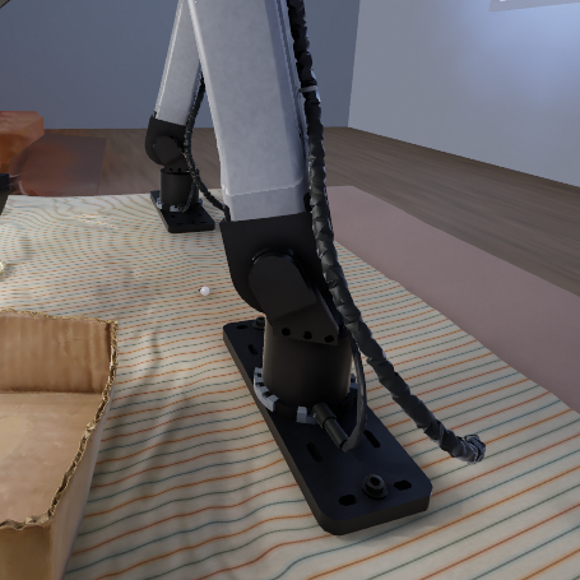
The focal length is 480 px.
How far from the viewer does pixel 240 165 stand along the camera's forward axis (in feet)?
0.902

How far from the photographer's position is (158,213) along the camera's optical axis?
0.725 m

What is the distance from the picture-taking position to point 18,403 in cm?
33.5

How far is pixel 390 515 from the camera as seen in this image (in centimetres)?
29.7

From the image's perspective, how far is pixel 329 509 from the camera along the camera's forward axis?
0.287 metres

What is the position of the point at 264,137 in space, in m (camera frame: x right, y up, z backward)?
(-0.016, 0.092, -0.267)

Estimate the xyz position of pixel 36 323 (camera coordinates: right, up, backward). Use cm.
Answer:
(-18.1, -2.1, -32.9)

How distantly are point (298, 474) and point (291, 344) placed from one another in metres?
0.072

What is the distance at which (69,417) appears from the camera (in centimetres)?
33.0

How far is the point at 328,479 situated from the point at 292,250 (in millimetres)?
130

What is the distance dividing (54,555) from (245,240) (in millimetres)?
174

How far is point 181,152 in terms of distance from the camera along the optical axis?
66.2 centimetres

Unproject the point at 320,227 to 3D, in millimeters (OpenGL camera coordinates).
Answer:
(14, 37, -259)

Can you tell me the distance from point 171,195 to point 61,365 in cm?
41.2

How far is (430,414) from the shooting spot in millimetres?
248

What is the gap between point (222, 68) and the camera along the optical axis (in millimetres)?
253

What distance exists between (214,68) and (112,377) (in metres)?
0.192

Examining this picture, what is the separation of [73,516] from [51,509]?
36mm
